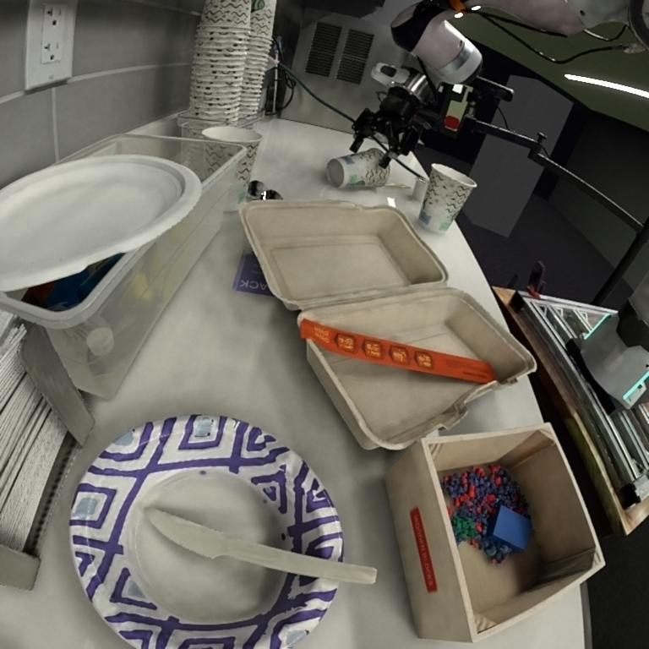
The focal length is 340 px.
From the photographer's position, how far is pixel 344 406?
24.7 cm

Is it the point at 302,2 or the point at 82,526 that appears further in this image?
the point at 302,2

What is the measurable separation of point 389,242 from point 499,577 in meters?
0.418

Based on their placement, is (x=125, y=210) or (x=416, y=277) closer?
(x=125, y=210)

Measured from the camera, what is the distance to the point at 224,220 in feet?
1.467

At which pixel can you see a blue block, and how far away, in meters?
(511, 523), 0.202 meters

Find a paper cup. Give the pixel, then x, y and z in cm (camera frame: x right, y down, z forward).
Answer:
(339, 171), at (2.9, -30.0, 60.9)

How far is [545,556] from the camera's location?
7.43 inches

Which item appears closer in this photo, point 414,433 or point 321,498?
point 321,498

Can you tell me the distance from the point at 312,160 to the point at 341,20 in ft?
2.146

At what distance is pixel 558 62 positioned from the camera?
30.7cm

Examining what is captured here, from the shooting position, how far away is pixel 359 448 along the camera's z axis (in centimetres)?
25.0

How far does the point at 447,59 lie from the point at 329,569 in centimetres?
68.1

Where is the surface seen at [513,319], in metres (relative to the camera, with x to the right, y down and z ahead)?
(0.401, -0.010, 0.635)

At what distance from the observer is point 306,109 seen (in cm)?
105.8

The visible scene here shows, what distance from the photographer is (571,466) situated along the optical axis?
1.502ft

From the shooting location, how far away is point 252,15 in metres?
0.414

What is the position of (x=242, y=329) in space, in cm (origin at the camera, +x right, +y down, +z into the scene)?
(-7.8, 0.5, 30.9)

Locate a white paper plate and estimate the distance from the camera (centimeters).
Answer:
(85,229), 20.2 centimeters

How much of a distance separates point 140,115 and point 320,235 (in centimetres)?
35.6
